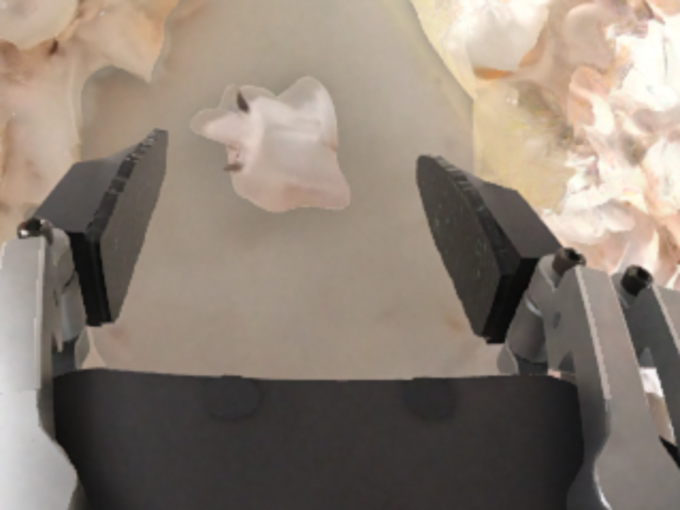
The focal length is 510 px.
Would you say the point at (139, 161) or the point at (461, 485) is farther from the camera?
the point at (139, 161)
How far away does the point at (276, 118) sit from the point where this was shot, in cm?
18.0 cm
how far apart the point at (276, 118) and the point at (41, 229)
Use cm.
12.8 cm
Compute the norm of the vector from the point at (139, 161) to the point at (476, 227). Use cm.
6.8 cm
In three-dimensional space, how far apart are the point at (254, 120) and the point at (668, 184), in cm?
16.1 cm
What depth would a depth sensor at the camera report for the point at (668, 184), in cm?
16.9 cm
